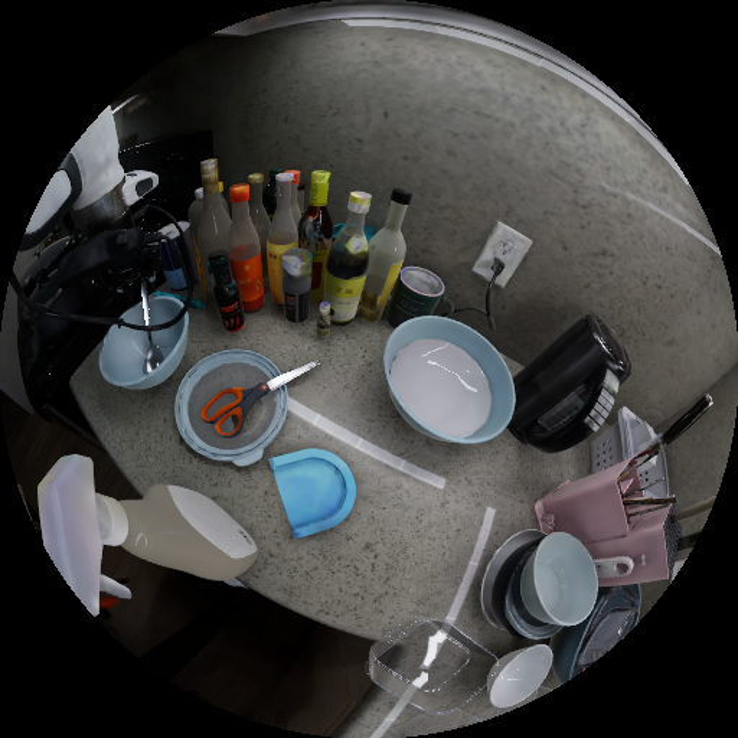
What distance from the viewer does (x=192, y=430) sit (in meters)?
0.309

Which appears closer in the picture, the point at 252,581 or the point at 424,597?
the point at 252,581

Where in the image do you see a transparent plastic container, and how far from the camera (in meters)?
[423,642], 0.201 meters

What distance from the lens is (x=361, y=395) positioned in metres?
0.412

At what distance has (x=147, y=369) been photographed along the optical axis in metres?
0.331

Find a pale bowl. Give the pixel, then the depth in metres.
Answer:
(548, 596), 0.196 metres

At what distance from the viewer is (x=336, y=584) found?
246mm

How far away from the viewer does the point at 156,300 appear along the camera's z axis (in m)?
0.336

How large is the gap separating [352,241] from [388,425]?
0.935 ft

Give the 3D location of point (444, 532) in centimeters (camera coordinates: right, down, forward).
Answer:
(11.1, 24.0, 31.0)

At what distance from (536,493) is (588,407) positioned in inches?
8.69

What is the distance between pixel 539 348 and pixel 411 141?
1.607 ft

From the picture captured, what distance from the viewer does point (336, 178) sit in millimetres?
401

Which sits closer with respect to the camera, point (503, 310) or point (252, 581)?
point (252, 581)

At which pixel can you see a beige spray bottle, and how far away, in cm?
[192, 541], 13.0 cm

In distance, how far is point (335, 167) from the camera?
385 mm

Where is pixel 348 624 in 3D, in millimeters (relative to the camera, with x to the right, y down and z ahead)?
(-27, 333, 212)

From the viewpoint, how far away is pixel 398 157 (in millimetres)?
333

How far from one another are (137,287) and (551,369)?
84.0 centimetres

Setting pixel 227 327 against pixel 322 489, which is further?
pixel 227 327
